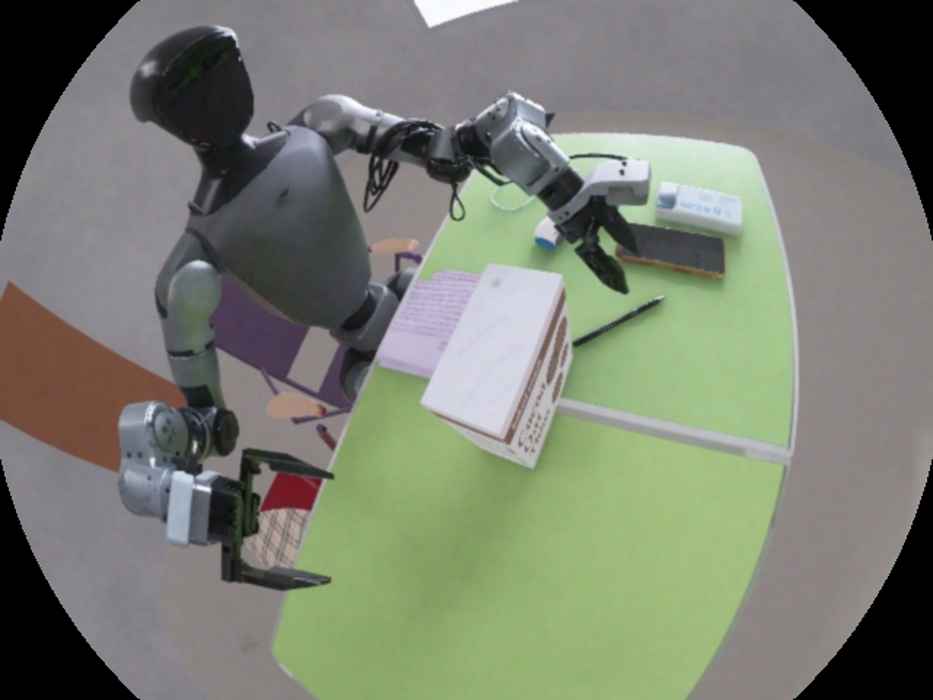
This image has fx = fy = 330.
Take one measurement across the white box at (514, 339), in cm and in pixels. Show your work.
Physical size ≈ 16.9 cm
Endpoints: (473, 443), (542, 271)
Size in the image = sqrt((542 - 473)^2 + (443 - 271)^2) = 185 px
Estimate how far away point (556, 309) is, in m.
0.265
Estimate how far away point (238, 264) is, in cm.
29.5
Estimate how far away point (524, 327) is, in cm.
24.8
